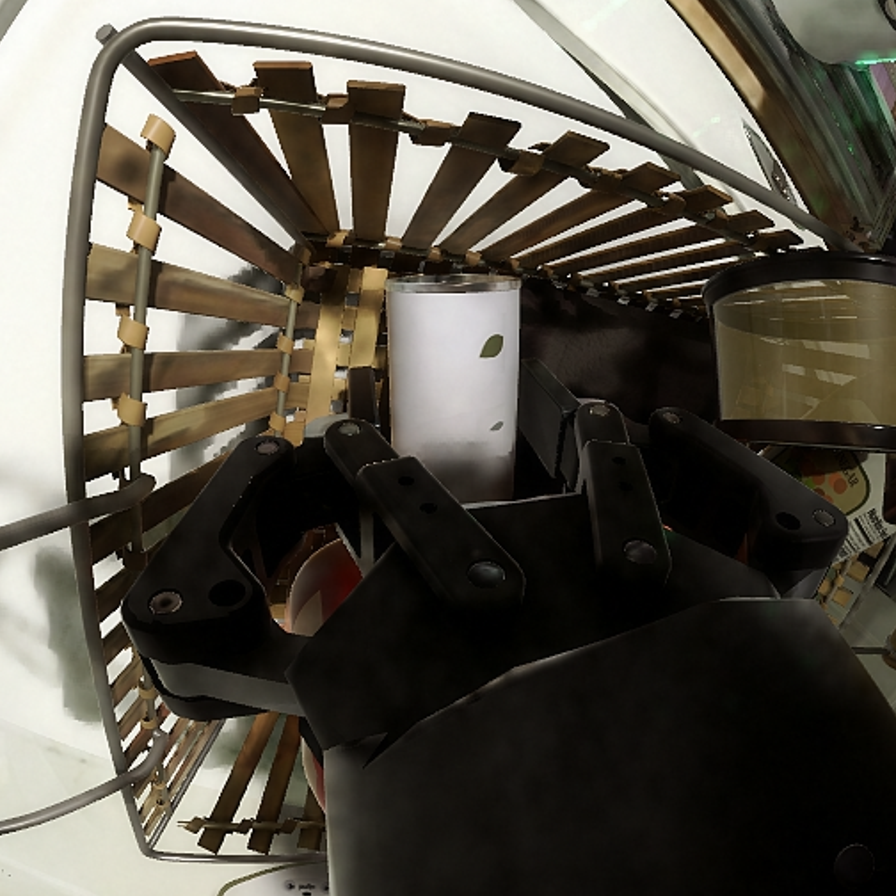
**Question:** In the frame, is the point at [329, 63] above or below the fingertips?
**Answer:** In the frame, the point at [329, 63] is above the fingertips.

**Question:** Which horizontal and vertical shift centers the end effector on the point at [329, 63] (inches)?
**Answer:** 1.3 inches to the left and 4.0 inches up in the gripper frame.

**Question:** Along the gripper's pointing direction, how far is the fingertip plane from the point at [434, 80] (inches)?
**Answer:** It's 1.4 inches.

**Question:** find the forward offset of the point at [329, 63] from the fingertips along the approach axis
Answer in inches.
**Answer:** The point at [329, 63] is 1.3 inches ahead.

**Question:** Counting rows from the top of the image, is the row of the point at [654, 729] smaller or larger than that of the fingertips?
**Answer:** The row number is larger for the point at [654, 729].

